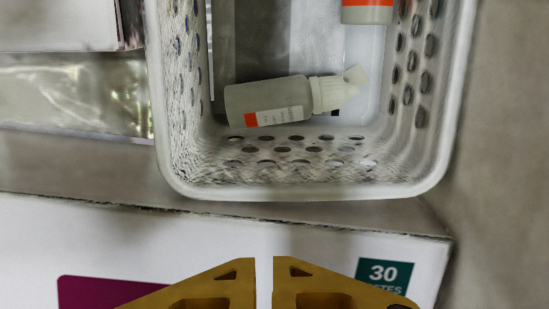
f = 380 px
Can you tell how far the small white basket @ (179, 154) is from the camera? roughly 17.1 cm
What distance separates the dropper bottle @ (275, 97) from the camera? roughly 18.7 cm
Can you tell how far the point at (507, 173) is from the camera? roughly 12.7 cm
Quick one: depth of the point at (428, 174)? roughly 16.6 cm
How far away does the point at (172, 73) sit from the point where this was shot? roughly 15.9 cm
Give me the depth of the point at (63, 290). roughly 16.6 cm
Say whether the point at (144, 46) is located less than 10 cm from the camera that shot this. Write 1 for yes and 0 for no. 0
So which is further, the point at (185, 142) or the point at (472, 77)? the point at (185, 142)
